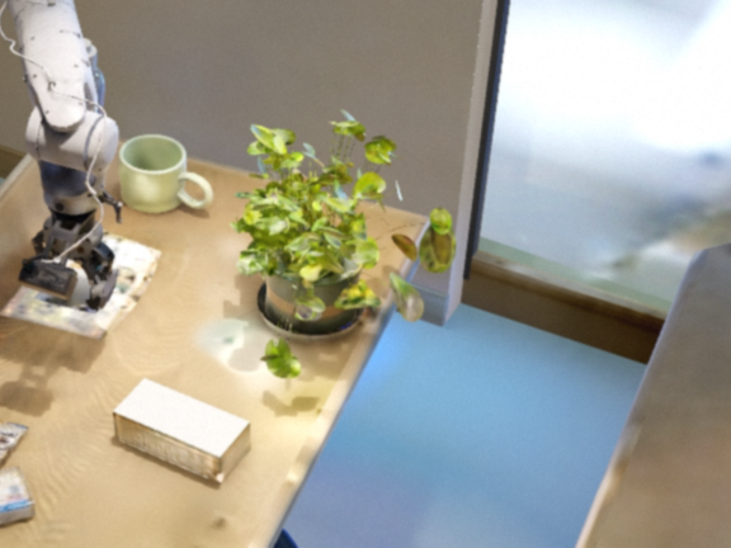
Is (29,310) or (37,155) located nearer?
(37,155)

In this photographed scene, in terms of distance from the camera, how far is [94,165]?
7.313ft

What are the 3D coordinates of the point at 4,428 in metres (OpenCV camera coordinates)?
(-0.473, 0.202, 2.328)

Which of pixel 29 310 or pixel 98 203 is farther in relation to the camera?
pixel 29 310

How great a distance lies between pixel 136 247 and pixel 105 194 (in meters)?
0.274

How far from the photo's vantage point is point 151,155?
108.41 inches

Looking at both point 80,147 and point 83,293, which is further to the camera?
point 83,293

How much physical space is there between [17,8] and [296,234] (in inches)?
18.76

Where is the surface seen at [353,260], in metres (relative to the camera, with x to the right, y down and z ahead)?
(-0.016, -0.017, 2.315)

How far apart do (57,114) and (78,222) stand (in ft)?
0.498

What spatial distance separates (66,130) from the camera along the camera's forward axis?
221.2 centimetres

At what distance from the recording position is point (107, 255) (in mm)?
2341

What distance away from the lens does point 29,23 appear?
7.552ft

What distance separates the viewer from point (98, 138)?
2.216 meters

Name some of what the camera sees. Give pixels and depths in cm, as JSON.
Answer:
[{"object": "white box", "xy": [138, 416], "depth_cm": 229.4}, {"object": "light green mug", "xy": [158, 188], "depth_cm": 267.8}, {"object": "dark plant saucer", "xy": [340, 332], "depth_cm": 250.5}, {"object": "green potted plant", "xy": [317, 280], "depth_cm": 245.5}]

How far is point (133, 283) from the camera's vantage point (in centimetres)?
257.8

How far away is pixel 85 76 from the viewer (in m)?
2.258

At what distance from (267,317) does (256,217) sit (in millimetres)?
165
